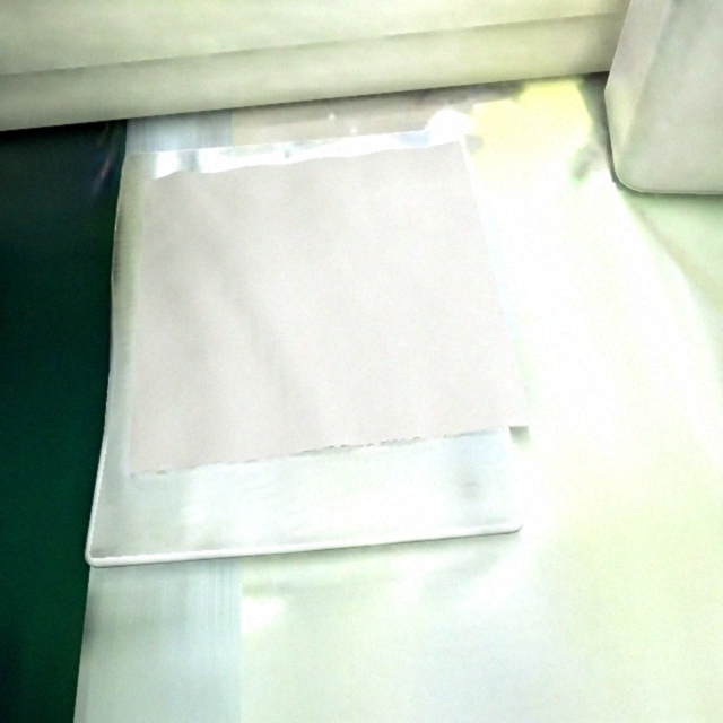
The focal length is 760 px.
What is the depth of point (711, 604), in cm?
16.7
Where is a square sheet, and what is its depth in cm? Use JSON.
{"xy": [377, 247], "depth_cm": 21.8}
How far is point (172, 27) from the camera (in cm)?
22.8
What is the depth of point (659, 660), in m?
0.16
